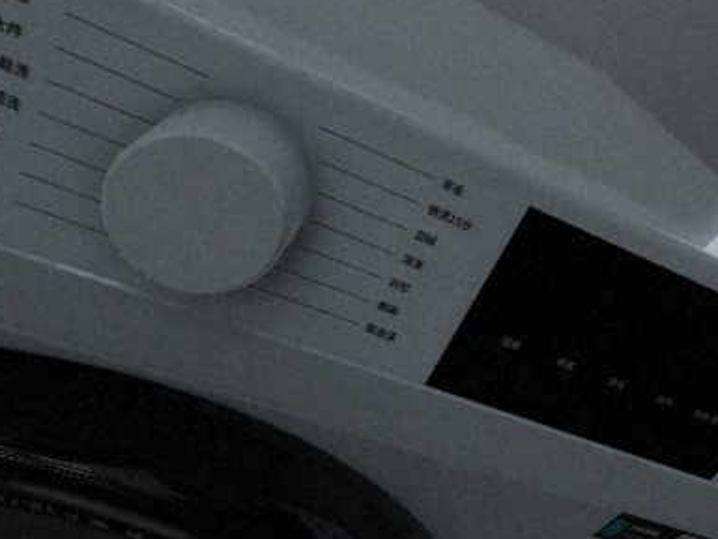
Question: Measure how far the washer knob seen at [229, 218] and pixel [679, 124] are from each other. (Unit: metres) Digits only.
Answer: 0.82

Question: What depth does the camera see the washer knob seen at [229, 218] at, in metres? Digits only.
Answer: 0.13

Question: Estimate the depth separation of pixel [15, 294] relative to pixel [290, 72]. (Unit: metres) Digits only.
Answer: 0.05

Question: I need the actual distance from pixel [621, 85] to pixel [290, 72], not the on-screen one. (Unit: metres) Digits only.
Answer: 0.71

